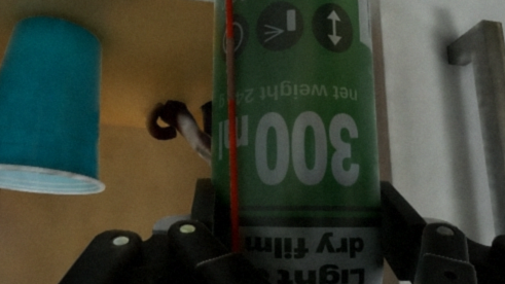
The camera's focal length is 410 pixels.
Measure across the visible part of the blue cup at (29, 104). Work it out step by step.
Actual size ≈ 13.4 cm
Opposite edges: (29, 16), (29, 192)
Size in pixels = 192 - 16 = 176 px
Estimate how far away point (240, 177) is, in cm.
13.8
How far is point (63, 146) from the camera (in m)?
0.263
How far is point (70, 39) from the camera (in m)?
0.288
